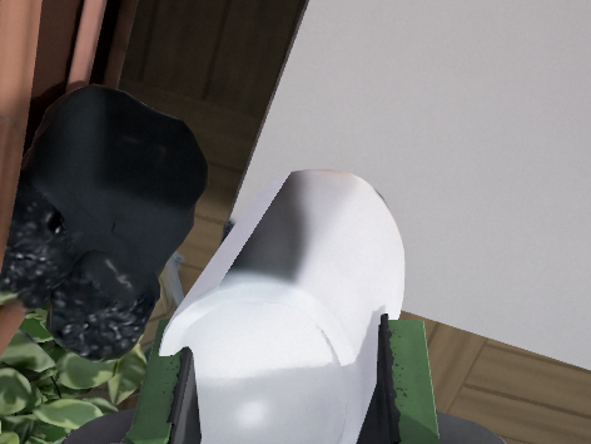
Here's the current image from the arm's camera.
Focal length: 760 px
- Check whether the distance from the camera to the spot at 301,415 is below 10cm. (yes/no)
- No
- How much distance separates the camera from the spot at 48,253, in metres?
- About 0.501m from the camera.
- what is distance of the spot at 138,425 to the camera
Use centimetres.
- 12.5cm or so.
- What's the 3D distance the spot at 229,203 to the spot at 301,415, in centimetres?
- approx 60.7cm
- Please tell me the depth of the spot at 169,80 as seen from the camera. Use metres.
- Depth: 0.696m.
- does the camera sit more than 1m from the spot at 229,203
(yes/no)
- No
